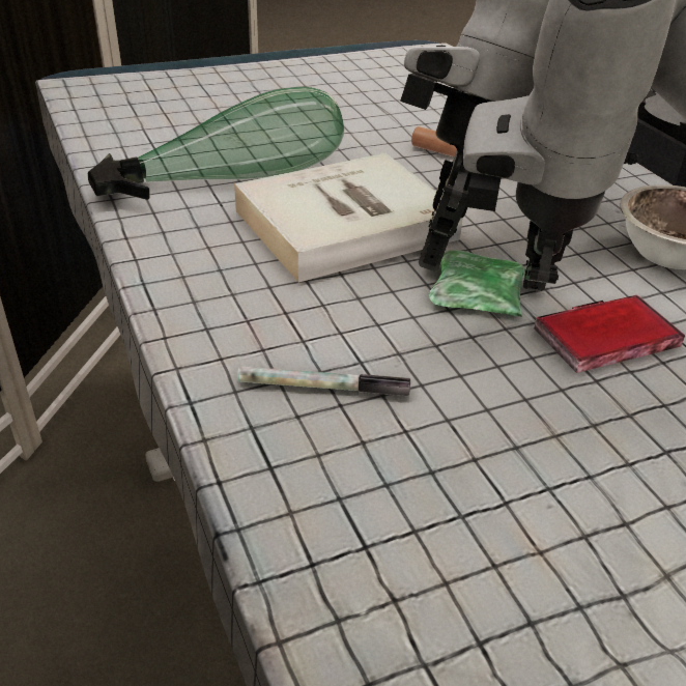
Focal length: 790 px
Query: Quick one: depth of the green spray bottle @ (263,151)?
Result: About 944 millimetres.
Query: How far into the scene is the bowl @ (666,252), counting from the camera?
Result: About 828 millimetres.
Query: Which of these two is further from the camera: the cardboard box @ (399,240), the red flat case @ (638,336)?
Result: The cardboard box.
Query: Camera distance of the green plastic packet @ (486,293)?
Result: About 788 millimetres.
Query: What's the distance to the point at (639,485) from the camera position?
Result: About 609 millimetres.
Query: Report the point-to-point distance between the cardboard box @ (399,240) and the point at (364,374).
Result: About 222 millimetres.
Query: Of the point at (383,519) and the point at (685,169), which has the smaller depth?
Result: The point at (383,519).
